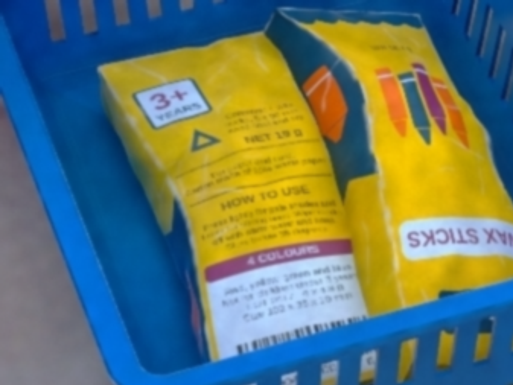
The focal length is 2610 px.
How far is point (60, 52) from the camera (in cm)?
54.7
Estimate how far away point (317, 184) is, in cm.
50.5
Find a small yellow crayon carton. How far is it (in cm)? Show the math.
Position in the image: (245, 280)
Edge pixels: (157, 222), (328, 155)
Apparent span = √((328 − 157)² + (222 − 155)²) = 184 px
Physical span ≈ 3.6 cm
Distance = focal length × physical span ÷ apparent span = 2610 × 3.6 ÷ 184 = 51.1 cm
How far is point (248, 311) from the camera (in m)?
0.484
